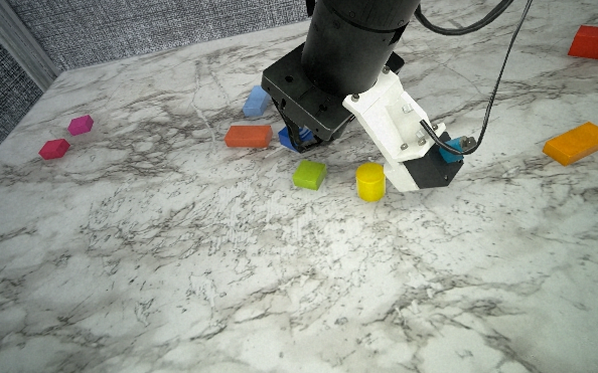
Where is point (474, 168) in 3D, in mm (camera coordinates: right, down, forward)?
(190, -20, 363)

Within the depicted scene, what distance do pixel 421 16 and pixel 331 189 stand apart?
20.5cm

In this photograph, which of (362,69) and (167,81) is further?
(167,81)

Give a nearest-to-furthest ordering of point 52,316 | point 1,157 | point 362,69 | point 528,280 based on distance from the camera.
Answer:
point 362,69 → point 528,280 → point 52,316 → point 1,157

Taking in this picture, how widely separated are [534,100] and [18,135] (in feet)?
2.663

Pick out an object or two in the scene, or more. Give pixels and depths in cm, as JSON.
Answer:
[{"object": "yellow cylinder", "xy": [374, 192], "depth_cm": 34.7}, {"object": "lime green block", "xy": [309, 169], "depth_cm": 38.9}, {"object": "orange block", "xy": [556, 147], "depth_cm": 34.3}, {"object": "pinkish-red block", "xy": [62, 146], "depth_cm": 53.7}, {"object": "orange-red block", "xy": [234, 136], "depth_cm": 46.0}, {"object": "light blue block", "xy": [251, 108], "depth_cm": 50.0}]

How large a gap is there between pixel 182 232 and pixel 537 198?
368 millimetres

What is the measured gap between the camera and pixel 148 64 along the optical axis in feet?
2.331

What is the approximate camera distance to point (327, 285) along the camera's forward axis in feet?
1.003

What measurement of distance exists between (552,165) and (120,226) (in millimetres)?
484

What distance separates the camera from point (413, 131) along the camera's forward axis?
0.781ft

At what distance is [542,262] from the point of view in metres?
0.281

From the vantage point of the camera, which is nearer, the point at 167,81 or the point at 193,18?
the point at 167,81

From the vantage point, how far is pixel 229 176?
0.431 metres

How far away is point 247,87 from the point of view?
57.1cm

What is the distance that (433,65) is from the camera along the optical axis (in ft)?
1.676

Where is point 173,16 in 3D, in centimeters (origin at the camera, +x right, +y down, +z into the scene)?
(-27.1, -36.8, 74.4)

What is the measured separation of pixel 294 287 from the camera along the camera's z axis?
31.1 centimetres
